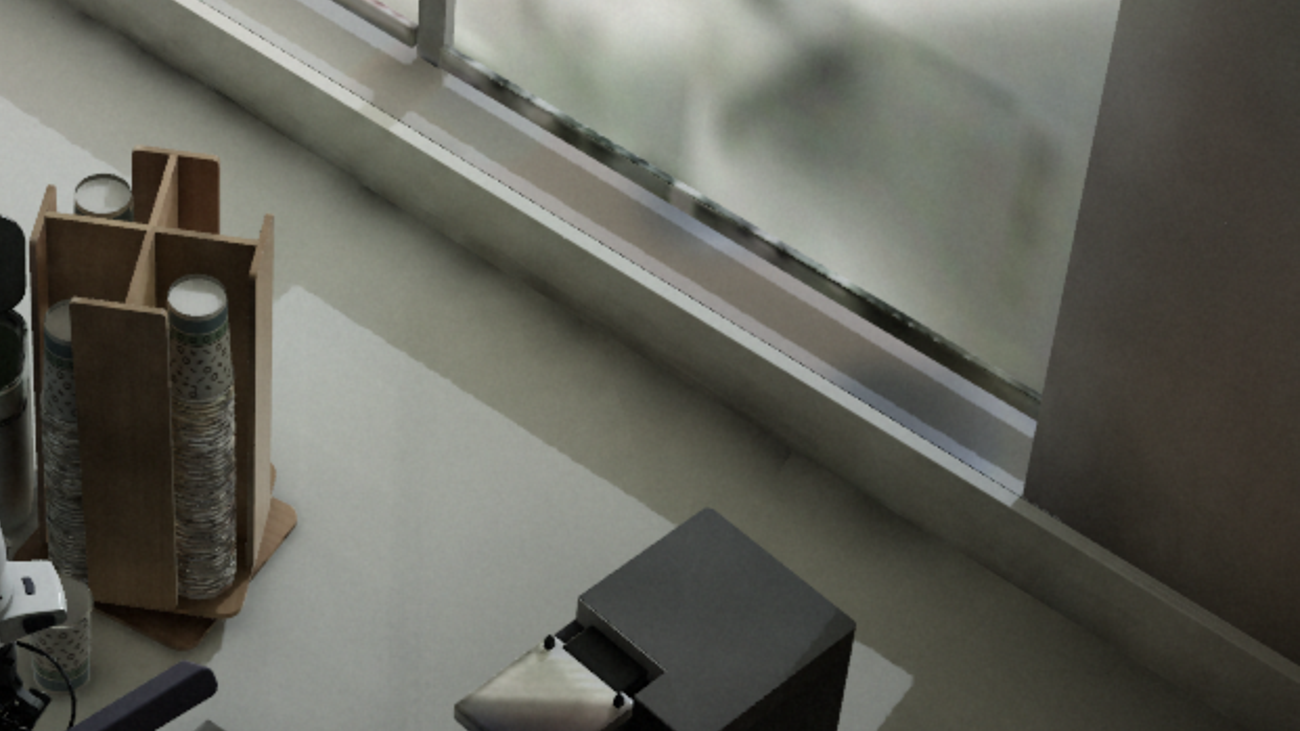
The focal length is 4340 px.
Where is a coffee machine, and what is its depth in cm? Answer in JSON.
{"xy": [706, 711], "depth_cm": 399.9}
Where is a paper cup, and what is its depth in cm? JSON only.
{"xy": [199, 331], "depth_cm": 418.3}
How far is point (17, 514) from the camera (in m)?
4.534
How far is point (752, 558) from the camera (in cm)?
413.3
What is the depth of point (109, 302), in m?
4.143
